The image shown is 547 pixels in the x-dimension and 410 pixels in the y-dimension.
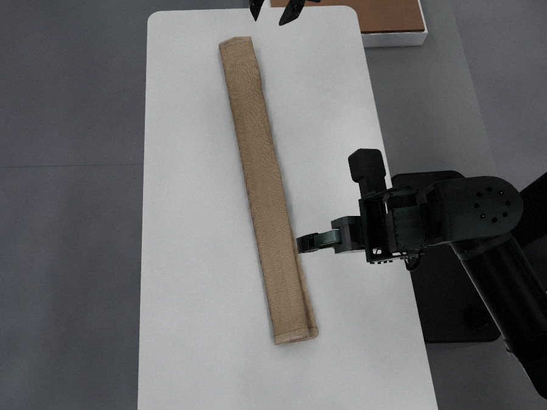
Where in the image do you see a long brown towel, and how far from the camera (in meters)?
(242, 73), 1.146 meters

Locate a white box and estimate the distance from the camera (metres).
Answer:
(401,36), 2.175 metres

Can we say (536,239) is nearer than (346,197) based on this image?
No

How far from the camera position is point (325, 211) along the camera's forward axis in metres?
1.026

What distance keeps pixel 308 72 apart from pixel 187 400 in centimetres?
85.1

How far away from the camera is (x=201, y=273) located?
95.5cm

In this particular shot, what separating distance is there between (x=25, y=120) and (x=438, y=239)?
2.014 meters

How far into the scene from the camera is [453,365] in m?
1.648

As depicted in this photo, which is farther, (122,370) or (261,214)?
(122,370)

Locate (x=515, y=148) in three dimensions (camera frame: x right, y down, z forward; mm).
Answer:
(1116, -262, 2027)

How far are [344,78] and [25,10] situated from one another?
6.311 ft

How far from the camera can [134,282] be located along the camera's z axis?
1.732 metres

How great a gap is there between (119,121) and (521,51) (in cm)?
202.0

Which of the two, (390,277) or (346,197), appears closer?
(390,277)

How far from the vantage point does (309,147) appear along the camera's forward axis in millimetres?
1092

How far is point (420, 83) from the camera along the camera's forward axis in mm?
2153

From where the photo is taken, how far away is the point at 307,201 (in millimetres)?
1035

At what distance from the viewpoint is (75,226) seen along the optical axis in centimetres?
181.5

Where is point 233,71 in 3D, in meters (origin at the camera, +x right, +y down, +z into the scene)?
(-0.103, -0.349, 1.152)
